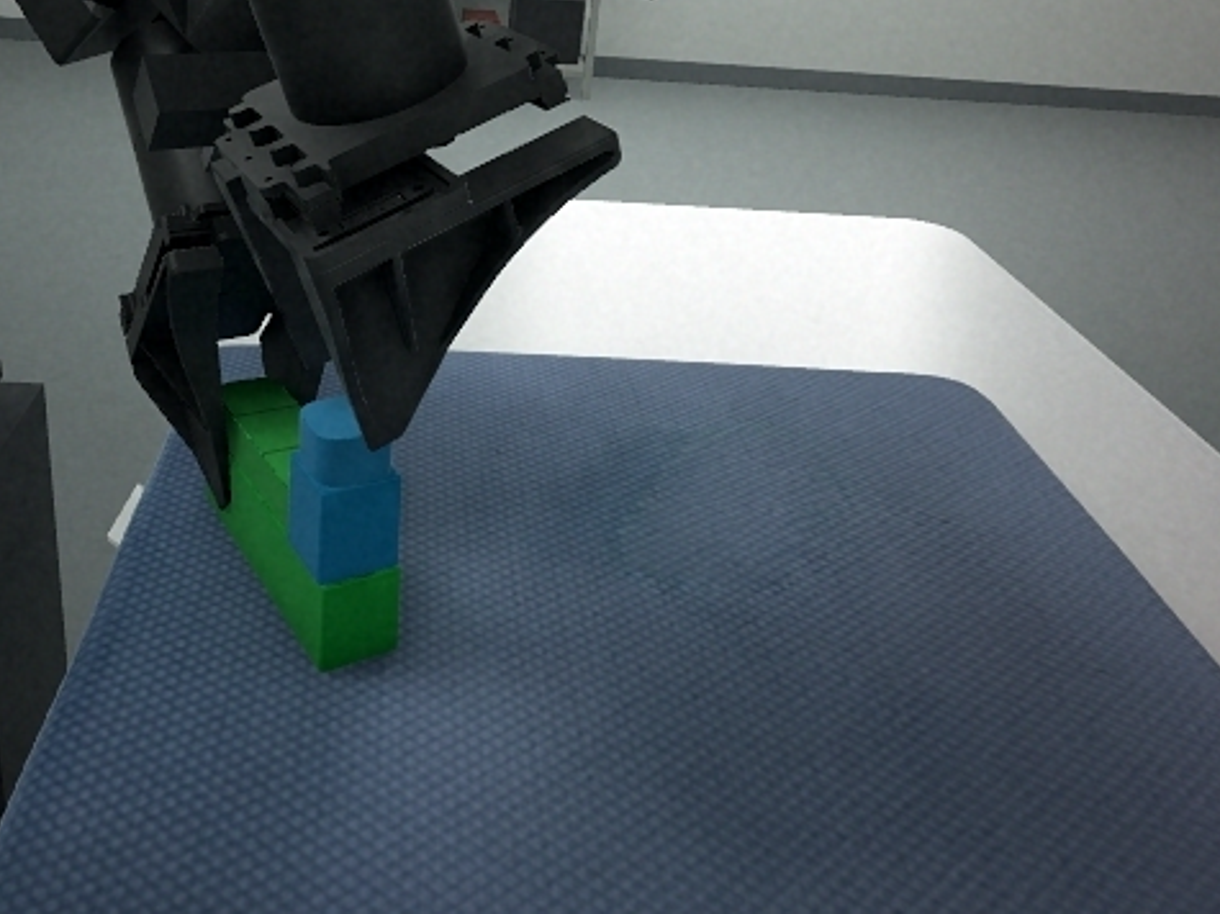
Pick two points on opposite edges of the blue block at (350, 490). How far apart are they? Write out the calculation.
Physical span ≈ 4.1 cm
Edge pixels: (290, 490), (400, 490)
Span in the image = 400 - 290 = 110 px
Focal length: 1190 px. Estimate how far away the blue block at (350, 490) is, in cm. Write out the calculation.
Depth = focal length · physical span / span in the image = 1190 · 4.1 / 110 = 44.4 cm
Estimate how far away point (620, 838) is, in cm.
37.8
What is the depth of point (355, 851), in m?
0.367
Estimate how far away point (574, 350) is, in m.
0.762
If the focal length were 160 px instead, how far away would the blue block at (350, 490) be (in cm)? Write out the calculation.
Depth = focal length · physical span / span in the image = 160 · 4.1 / 110 = 6.0 cm
